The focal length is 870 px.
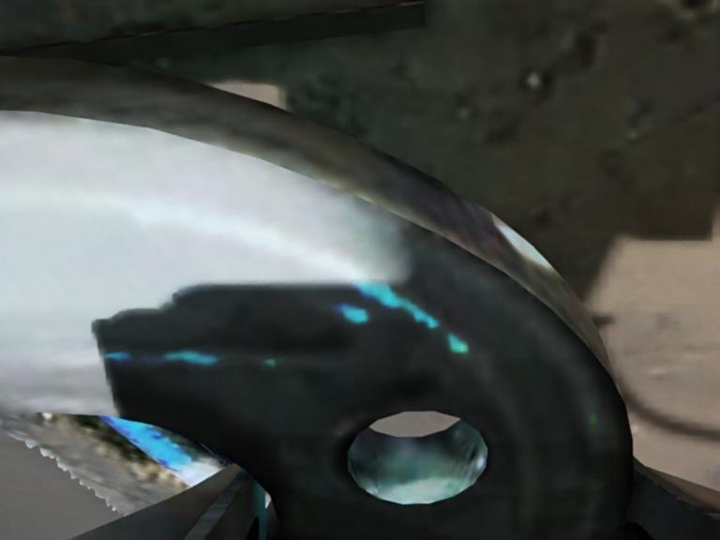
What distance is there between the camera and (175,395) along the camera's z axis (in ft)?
0.43

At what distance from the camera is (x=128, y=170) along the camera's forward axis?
0.11 meters

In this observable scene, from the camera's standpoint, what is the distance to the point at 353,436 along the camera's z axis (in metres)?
0.14

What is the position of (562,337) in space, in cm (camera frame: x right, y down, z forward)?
(2.9, 1.0, 12.5)

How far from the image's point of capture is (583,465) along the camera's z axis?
14.2 centimetres

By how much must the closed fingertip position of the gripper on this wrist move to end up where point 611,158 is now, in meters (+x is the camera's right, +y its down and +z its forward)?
(0.057, -0.073, 0.081)

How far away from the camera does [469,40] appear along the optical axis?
0.737 feet

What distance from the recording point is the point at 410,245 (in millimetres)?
115

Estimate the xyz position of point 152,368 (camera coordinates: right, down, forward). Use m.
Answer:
(-0.031, 0.015, 0.128)

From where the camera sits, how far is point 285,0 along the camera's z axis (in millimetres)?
219

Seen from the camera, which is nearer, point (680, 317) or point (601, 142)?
point (601, 142)

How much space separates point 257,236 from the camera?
0.373 ft

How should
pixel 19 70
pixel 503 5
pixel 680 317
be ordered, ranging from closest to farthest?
pixel 19 70
pixel 503 5
pixel 680 317

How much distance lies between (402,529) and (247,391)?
4.2 cm

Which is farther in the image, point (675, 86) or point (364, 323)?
point (675, 86)

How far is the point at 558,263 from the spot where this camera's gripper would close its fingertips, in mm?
122

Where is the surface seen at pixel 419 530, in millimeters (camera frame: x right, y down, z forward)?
(10, 46, 152)

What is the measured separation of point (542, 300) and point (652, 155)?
0.14 m

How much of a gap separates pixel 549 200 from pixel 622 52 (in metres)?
0.05

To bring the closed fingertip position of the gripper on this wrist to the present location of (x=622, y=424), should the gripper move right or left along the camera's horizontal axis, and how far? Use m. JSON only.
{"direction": "right", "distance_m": 0.027}

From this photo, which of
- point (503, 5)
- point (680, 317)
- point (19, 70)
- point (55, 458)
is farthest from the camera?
point (55, 458)

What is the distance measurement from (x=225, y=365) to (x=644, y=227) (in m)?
0.17

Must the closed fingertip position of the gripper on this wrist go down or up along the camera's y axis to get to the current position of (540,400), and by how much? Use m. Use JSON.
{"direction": "up", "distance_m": 0.021}

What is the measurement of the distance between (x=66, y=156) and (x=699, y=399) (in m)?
0.26

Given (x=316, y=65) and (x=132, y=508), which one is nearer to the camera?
(x=316, y=65)

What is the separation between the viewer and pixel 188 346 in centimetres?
12.5
